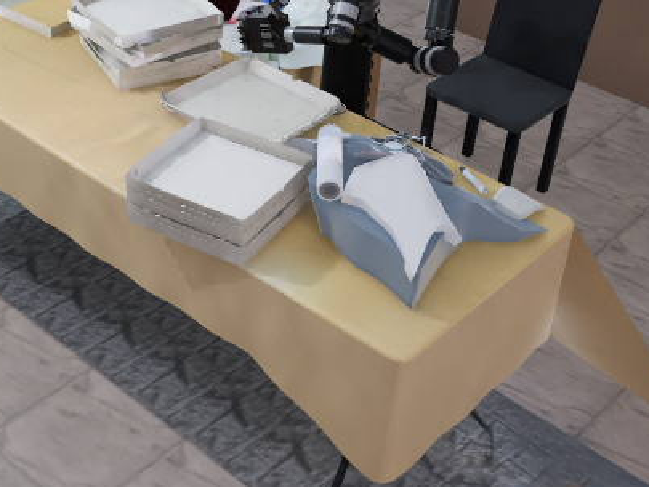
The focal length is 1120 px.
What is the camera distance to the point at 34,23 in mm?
3537

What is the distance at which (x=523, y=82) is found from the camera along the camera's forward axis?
420.1cm

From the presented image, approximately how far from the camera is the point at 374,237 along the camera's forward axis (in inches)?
102.62

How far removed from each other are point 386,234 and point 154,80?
1.076 m

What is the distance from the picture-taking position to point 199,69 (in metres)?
3.381

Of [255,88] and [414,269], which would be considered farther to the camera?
[255,88]

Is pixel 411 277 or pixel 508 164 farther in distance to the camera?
pixel 508 164

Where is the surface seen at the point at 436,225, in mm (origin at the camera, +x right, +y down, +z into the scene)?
(259, -43, 2595)

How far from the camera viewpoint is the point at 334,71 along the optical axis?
138.15 inches

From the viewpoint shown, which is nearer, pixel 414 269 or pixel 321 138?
pixel 414 269

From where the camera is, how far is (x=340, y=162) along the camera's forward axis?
2732mm

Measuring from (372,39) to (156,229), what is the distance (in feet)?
2.458

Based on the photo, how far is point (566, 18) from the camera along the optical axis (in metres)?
4.104

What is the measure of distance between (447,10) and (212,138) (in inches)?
27.56

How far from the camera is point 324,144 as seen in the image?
2.775 metres

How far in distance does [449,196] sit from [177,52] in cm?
104.6

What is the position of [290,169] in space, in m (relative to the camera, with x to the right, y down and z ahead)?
(-0.085, -0.189, 2.838)
